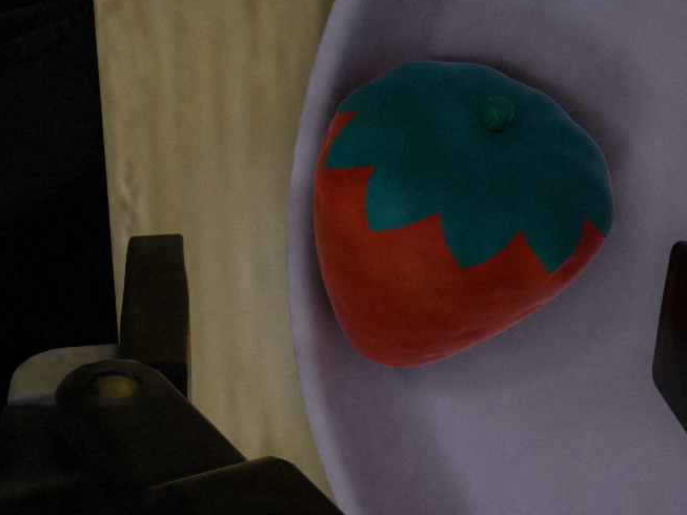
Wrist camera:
What's the spacing between the jaw tips and the spot at pixel <385, 395>? Use a full sentence. The spot at pixel <385, 395> lies roughly 0.060 m from the fingertips.
Should the gripper go up or down in the onboard camera view so it's aimed squarely at the spot at pixel <459, 476>? Use a full sentence. Judging by the wrist camera, the tool tip reaches alignment with the spot at pixel <459, 476> by moving down.
For alignment with the spot at pixel <459, 476>, what lateral step should the arm take? Use a full sentence. Compared with the fingertips, the spot at pixel <459, 476> sits off to the side by 0.020 m right.
Please report the distance between the lens and the spot at pixel <459, 476>. Use a full sentence. The range from the camera to the spot at pixel <459, 476> is 0.231 m.
